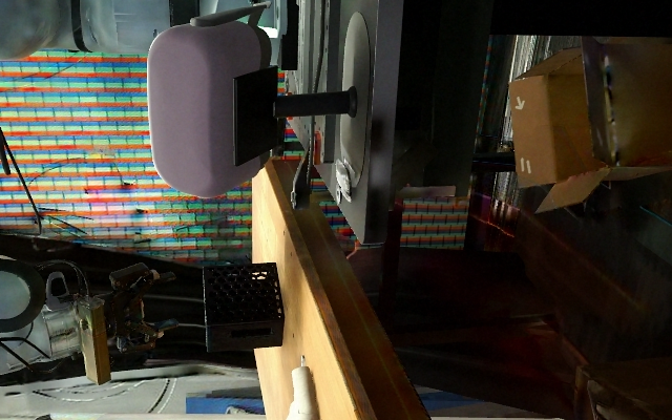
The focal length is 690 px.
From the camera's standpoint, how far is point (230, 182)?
65.1 cm

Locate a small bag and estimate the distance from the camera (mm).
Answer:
(345, 187), 747 mm

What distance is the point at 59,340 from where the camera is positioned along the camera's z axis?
104.4 centimetres

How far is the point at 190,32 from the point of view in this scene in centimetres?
60.6

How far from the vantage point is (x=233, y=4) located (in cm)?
85.2

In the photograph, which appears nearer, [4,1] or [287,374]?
[4,1]

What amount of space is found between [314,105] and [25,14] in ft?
1.15

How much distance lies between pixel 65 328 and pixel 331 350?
47.8 cm

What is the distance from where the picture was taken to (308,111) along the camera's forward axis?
69.2cm

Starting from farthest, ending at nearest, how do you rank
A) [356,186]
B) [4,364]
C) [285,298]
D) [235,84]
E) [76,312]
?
[285,298]
[76,312]
[4,364]
[356,186]
[235,84]

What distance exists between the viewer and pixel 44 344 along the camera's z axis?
1.03 m

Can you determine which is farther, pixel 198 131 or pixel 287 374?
pixel 287 374

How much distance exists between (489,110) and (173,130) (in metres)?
1.52

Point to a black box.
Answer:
[232,307]

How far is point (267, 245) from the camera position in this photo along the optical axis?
142.2cm

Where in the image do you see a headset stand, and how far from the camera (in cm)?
[258,130], 66.3 cm

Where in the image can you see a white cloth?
[302, 383]

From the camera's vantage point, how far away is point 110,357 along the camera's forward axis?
106.3 centimetres

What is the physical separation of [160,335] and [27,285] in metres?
0.29

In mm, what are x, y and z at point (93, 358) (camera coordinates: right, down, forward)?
(-362, 222, 1028)

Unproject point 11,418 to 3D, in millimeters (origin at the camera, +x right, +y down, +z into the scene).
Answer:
(-1087, 697, 2298)
